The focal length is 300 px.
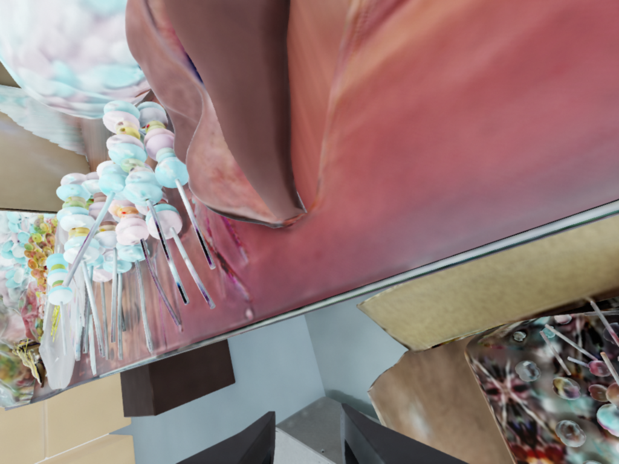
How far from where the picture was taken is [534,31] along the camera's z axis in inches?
4.05

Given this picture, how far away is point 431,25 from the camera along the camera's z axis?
126 mm

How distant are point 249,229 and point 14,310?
2.478 feet

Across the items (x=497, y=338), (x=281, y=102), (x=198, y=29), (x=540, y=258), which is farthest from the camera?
(x=497, y=338)

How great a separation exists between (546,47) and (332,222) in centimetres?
10.4

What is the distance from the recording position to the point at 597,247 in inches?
11.27

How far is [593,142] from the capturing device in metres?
0.092

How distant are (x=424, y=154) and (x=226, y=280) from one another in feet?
0.506

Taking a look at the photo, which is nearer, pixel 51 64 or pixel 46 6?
pixel 46 6

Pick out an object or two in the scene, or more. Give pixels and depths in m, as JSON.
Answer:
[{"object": "candy skewer", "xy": [170, 171], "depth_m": 0.233}, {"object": "brown cloth", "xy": [245, 168], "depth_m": 0.154}]

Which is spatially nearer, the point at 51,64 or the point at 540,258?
the point at 51,64

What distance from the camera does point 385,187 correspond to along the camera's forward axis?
13.7 cm

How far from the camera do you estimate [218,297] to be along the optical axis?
22.0cm

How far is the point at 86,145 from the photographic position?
0.470 m

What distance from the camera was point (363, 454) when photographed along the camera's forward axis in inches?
3.28

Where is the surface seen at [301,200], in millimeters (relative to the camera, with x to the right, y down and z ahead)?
(-5, -18, 169)

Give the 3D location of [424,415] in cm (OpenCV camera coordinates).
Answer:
(14.7, 23.5, 38.4)

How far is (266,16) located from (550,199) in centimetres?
17.0
